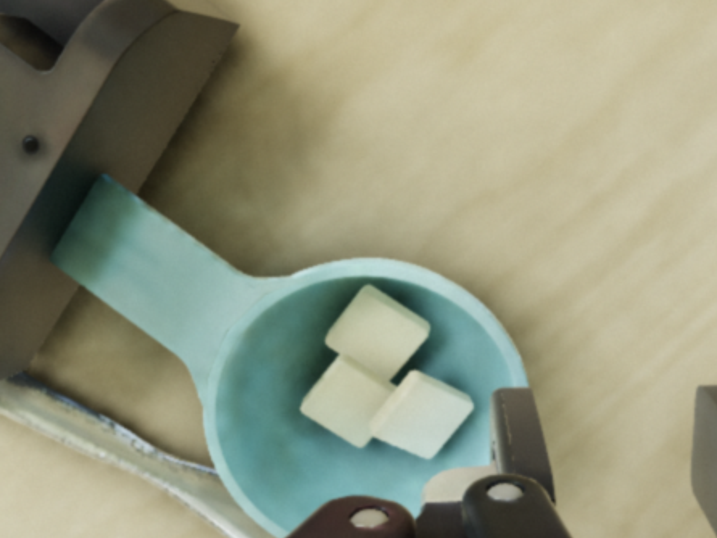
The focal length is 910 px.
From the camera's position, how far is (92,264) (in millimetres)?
197

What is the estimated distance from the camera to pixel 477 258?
21.8 centimetres

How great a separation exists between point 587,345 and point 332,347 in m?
0.062

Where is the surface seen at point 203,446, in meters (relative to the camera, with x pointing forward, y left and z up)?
(0.239, 0.040, -0.046)

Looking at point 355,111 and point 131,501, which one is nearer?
point 355,111

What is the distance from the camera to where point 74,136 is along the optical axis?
172 millimetres

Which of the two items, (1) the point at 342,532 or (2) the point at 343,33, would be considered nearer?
(1) the point at 342,532

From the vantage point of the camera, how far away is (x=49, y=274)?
0.204m

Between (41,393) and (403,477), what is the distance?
3.65 inches

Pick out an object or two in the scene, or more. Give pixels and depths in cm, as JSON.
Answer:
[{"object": "tile", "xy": [342, 411], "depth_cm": 22.0}]

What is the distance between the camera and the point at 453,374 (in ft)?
0.730

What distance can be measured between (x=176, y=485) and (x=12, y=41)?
11.4 cm

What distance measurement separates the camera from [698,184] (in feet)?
0.683

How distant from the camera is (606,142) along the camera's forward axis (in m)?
0.208

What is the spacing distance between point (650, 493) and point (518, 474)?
114 millimetres

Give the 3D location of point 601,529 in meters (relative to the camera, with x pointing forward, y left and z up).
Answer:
(0.232, -0.064, -0.068)

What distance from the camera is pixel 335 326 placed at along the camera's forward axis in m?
0.216

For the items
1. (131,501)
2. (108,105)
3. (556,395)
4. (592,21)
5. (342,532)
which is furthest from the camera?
(131,501)
